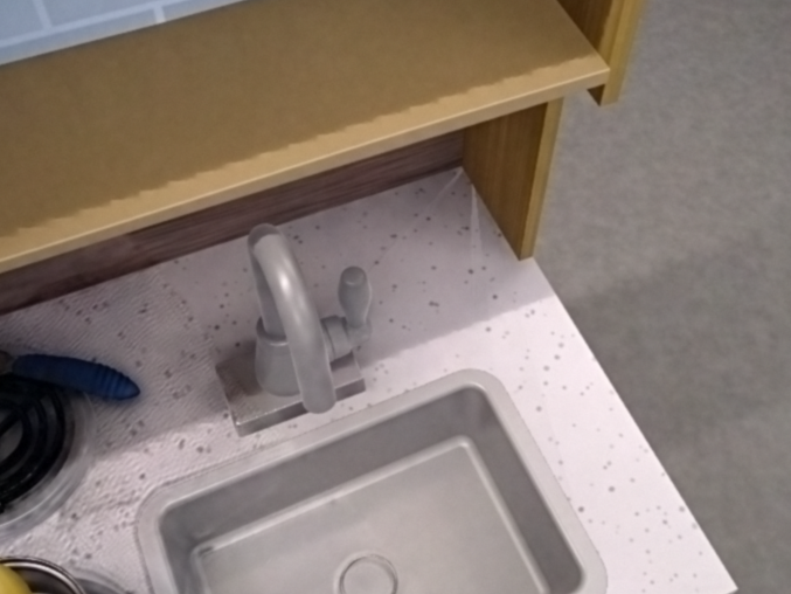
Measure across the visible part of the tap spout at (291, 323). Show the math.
Actual size: about 10.8 cm
Endpoints: (258, 224), (321, 413)
Size in pixels = sqrt((321 - 258)^2 + (413 - 224)^2) = 199 px
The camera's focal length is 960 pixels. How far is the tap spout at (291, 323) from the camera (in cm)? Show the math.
Distance from the camera = focal length * actual size / size in pixels = 960 * 10.8 / 199 = 52.1 cm
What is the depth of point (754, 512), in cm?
127.3
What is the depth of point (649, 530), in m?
0.619
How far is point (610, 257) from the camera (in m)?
1.505
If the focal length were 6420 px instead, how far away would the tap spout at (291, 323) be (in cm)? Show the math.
Distance from the camera = focal length * actual size / size in pixels = 6420 * 10.8 / 199 = 348.4 cm
